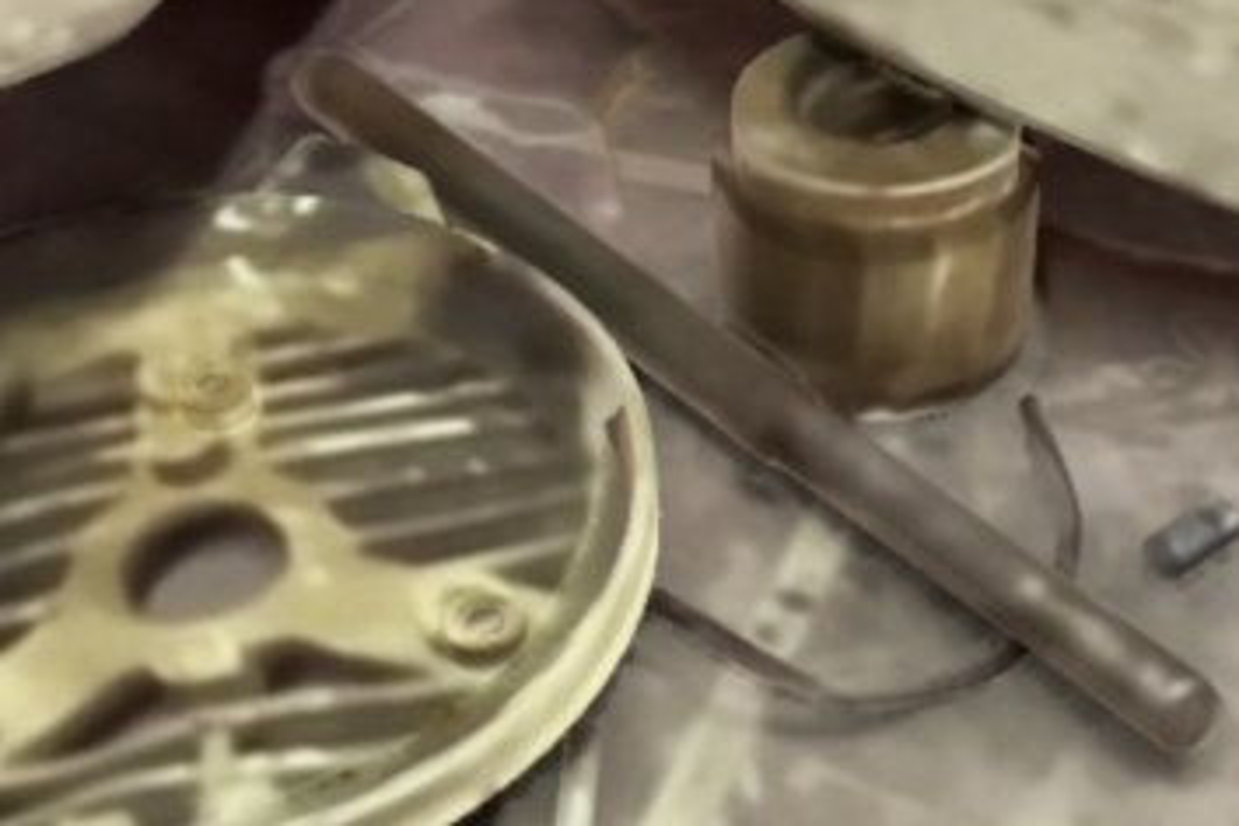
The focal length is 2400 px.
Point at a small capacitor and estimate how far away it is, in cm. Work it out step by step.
Location: (1167, 544)
Edges: (1148, 569), (1235, 509)
Apparent size = √((1235 − 1148)² + (569 − 509)²) = 106 px
Physical size ≈ 1.3 cm
Depth = focal length × physical size / apparent size = 2400 × 1.3 / 106 = 29.4 cm
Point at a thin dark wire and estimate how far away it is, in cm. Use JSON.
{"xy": [694, 617], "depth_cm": 29.6}
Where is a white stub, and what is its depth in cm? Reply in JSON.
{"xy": [582, 796], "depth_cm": 27.5}
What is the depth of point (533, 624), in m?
0.296
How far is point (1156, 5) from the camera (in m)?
0.324
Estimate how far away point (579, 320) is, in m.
0.320
